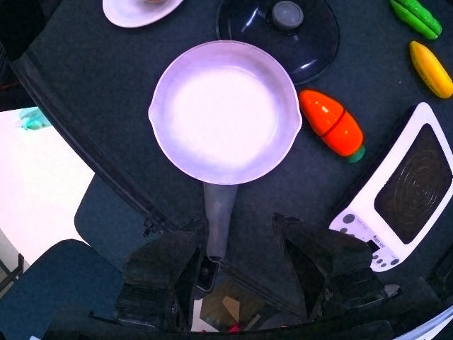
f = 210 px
Would the gripper still be short of the green toy vegetable at (405, 16) after advancing 3 centimeters in the direction it points?
A) Yes
B) No
Answer:
A) Yes
how far is the yellow banana at (445, 86) away from the gripper tips
A) 27.4 centimeters
B) 38.9 centimeters
C) 19.4 centimeters
Answer:
A) 27.4 centimeters
The green toy vegetable at (405, 16) sideways from the fingers: how far?
A) 19.2 centimeters to the left
B) 19.2 centimeters to the right
Answer:
B) 19.2 centimeters to the right
Of the spot at pixel (212, 1) and the spot at pixel (417, 60), which is nearer to your fingertips?
A) the spot at pixel (417, 60)
B) the spot at pixel (212, 1)
Answer:
B) the spot at pixel (212, 1)
How far is the spot at pixel (329, 176) from the fingertips, broken down into sideways, up-down and forward-back?
A) 9.7 centimeters to the left, 0.6 centimeters up, 6.2 centimeters forward
B) 9.7 centimeters to the right, 0.6 centimeters up, 6.2 centimeters forward
Answer:
B) 9.7 centimeters to the right, 0.6 centimeters up, 6.2 centimeters forward
